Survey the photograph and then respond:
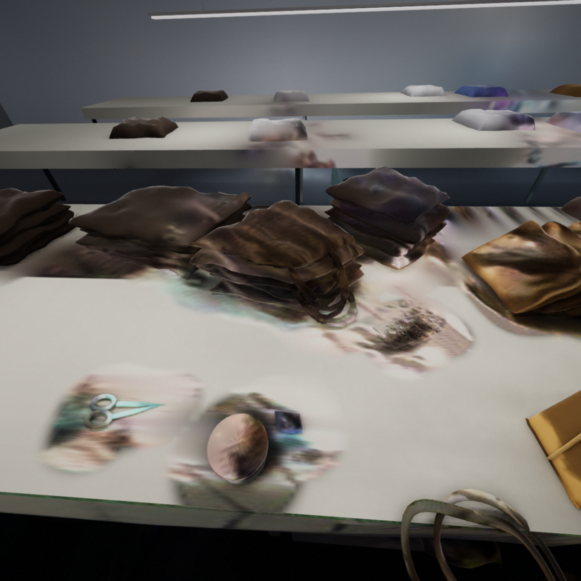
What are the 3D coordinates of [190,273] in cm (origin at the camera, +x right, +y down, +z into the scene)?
(-34.2, -5.8, 93.6)

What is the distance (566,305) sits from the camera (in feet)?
2.45

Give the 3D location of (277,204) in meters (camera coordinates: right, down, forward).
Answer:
(-0.046, -0.308, 0.970)

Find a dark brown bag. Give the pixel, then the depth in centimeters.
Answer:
[309,237], 78.8 centimeters

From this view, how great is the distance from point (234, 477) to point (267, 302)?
1.529ft

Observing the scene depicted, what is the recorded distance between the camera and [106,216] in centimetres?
97.8

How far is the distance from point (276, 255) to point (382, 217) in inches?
15.16

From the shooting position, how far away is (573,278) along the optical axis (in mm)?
726

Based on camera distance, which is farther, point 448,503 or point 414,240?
point 414,240

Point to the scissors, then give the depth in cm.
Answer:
(93, 426), 56.4 cm

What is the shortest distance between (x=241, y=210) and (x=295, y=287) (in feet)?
1.65

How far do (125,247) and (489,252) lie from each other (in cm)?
125.0

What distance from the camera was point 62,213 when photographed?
114.6 centimetres

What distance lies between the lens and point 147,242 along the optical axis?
93.6 cm

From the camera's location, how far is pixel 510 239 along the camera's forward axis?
0.89m

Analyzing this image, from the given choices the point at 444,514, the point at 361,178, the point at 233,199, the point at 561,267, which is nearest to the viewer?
the point at 444,514

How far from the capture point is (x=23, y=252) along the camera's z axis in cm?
103.8

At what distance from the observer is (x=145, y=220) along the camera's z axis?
95.3cm
